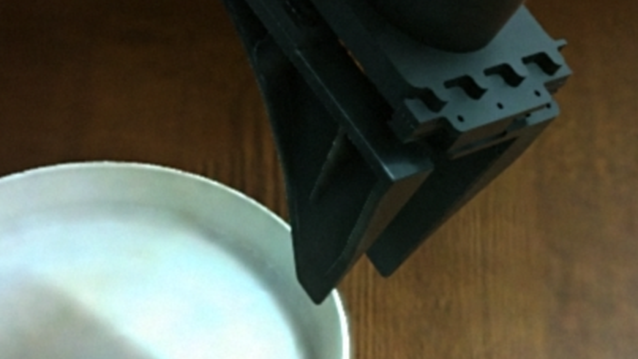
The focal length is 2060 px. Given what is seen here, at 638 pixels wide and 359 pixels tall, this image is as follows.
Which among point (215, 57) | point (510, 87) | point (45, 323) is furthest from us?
point (215, 57)

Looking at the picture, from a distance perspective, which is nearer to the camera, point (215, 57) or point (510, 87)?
point (510, 87)

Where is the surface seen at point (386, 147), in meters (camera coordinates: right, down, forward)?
(0.020, -0.010, 0.624)

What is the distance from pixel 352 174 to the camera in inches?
25.63

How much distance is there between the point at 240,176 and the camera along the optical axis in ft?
2.761

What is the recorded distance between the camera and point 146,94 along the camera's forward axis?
0.874 metres

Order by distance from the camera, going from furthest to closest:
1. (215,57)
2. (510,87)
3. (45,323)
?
(215,57) → (45,323) → (510,87)

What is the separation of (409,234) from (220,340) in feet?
0.366

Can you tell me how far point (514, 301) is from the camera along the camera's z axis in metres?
0.794

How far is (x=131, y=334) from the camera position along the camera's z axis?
0.775m

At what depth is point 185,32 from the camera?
35.40 inches

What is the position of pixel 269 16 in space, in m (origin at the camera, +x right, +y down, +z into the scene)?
(-0.015, -0.050, 0.634)

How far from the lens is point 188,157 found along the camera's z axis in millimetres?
849

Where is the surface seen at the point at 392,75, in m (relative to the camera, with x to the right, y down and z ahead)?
(0.022, -0.031, 0.613)

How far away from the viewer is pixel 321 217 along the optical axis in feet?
2.186

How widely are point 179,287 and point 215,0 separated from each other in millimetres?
170

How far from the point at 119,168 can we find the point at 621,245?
200 mm

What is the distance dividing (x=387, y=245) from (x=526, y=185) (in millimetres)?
147

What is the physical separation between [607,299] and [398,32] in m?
0.212

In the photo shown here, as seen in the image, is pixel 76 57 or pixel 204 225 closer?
pixel 204 225

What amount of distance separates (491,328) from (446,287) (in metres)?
0.027

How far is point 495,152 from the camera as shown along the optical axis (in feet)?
2.186
